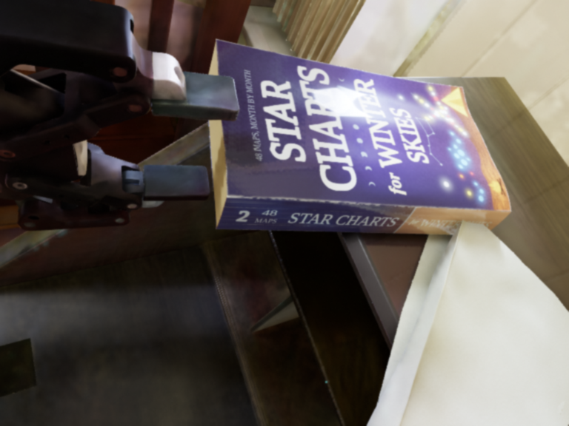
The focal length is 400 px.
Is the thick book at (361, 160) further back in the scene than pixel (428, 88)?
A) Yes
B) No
B
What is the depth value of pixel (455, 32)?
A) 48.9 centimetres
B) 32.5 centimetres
A
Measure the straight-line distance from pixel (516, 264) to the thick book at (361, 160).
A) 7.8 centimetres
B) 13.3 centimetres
B
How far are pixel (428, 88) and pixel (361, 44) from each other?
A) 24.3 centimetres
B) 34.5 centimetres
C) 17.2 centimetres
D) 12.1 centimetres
B
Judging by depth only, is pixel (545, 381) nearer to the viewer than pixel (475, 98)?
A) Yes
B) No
A
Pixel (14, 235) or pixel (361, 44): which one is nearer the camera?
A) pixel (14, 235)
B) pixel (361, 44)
B
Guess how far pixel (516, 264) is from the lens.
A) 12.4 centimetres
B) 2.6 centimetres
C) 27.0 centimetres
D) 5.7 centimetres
C
